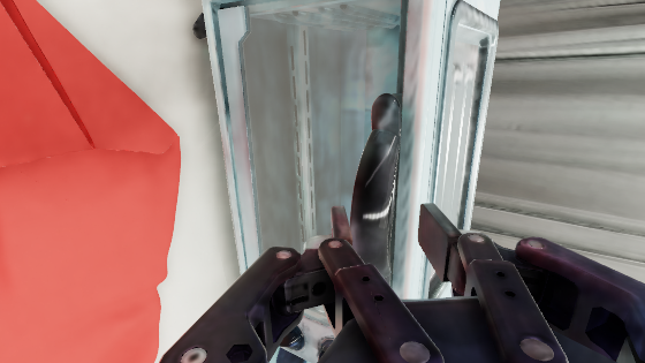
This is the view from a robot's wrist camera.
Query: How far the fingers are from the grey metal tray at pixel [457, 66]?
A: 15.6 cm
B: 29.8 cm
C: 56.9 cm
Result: A
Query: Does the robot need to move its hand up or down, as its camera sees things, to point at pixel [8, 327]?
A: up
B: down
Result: B
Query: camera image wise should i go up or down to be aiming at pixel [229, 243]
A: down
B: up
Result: A
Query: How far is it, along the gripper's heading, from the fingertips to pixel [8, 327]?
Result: 1.9 cm
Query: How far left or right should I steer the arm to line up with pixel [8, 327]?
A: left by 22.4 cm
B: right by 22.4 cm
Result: A
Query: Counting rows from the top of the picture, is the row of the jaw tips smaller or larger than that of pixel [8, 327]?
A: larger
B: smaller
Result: B
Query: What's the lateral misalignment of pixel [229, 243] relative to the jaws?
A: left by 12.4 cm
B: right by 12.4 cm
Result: A
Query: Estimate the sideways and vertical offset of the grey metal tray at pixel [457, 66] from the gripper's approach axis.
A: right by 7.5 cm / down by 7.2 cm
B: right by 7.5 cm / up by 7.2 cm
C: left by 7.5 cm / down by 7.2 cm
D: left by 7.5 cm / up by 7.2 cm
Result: B
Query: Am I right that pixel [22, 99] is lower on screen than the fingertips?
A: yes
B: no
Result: B
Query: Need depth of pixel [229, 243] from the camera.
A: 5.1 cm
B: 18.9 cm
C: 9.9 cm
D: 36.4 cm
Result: D
